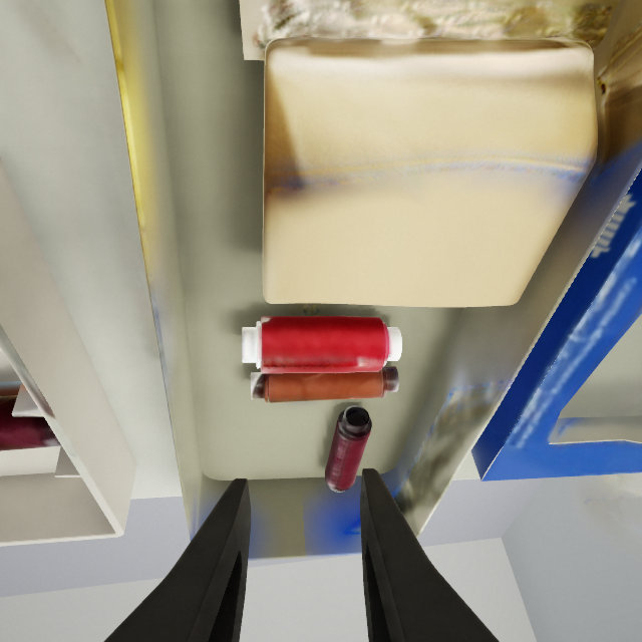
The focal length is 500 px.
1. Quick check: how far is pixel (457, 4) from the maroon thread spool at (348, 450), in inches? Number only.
7.1
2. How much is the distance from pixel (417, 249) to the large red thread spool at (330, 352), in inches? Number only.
2.3
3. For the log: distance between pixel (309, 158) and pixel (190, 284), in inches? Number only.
3.0
